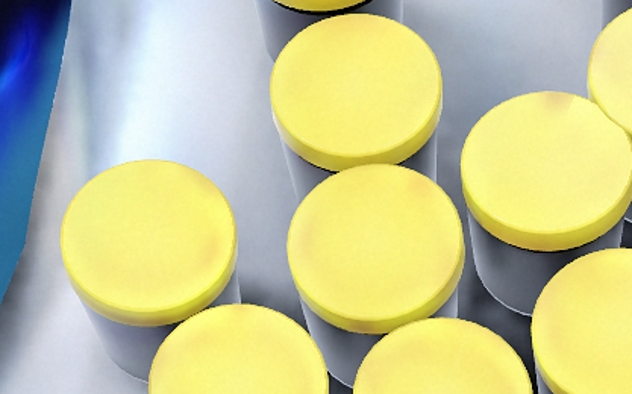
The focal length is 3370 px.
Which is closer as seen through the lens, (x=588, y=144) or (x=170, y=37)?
(x=588, y=144)

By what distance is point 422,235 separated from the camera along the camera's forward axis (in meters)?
0.610

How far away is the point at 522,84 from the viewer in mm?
685

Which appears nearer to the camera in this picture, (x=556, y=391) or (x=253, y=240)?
(x=556, y=391)

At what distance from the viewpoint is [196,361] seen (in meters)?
0.600

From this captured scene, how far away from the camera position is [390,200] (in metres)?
0.614

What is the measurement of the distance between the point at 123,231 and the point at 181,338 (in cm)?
2.4

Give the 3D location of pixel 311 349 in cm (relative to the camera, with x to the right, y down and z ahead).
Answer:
(-0.1, 2.7, 60.1)

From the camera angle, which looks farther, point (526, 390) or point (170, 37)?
point (170, 37)

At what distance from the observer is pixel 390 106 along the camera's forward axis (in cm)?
62.2

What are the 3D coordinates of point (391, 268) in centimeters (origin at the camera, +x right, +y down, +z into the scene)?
(1.4, 1.3, 60.7)

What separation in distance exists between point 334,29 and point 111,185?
0.172ft

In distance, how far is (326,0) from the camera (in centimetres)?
63.4

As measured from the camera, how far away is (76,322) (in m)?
0.662

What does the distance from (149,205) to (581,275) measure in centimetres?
8.0

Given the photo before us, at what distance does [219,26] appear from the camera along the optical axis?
2.269 ft

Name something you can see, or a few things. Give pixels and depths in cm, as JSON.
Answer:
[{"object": "capped tube", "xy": [369, 64], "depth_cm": 62.7}]

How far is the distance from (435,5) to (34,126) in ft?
0.298
